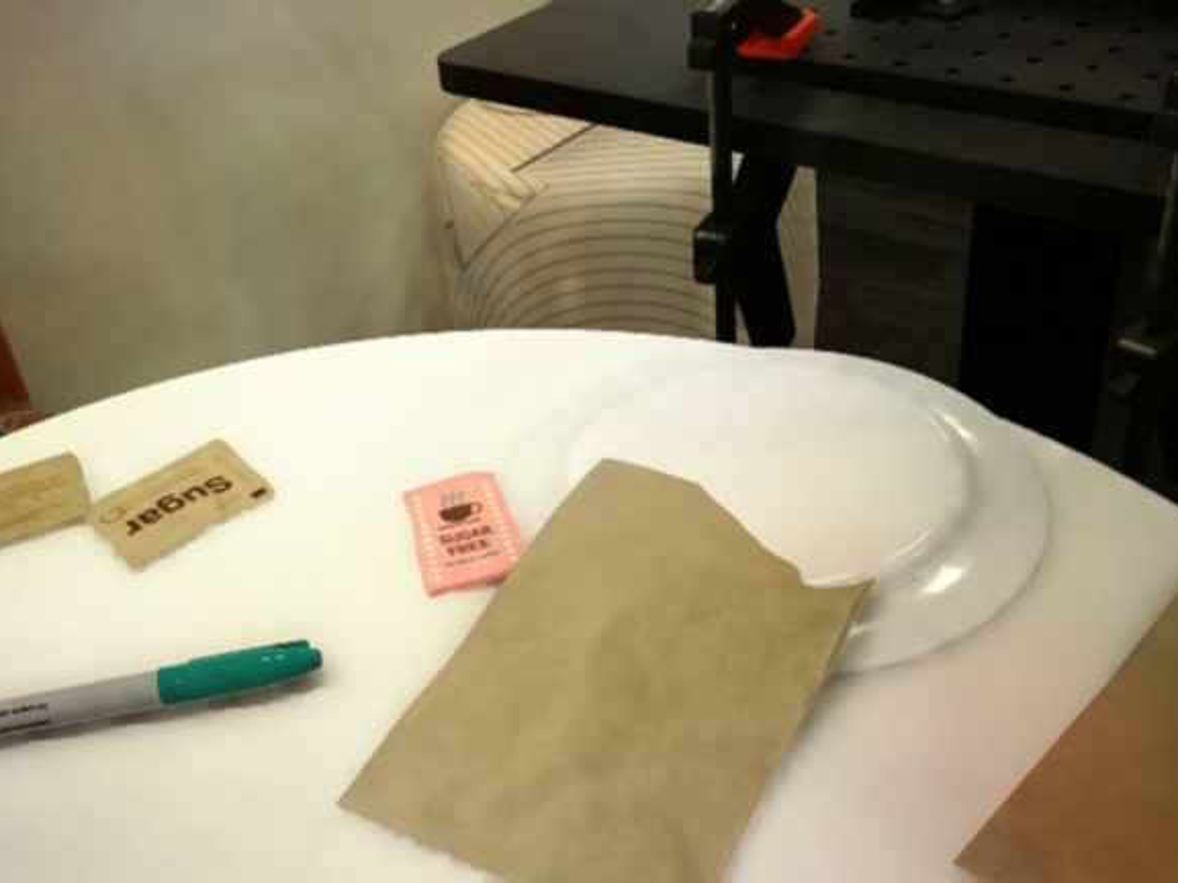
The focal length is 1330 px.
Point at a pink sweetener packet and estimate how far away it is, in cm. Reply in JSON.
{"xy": [463, 522], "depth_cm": 47.1}
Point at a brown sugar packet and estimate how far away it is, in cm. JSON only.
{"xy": [183, 512], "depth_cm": 49.7}
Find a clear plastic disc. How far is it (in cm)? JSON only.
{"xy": [868, 475], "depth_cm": 44.9}
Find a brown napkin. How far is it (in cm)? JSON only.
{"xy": [635, 765], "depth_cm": 37.1}
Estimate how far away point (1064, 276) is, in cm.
64.8
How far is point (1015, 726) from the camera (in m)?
0.369
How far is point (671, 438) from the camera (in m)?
0.481
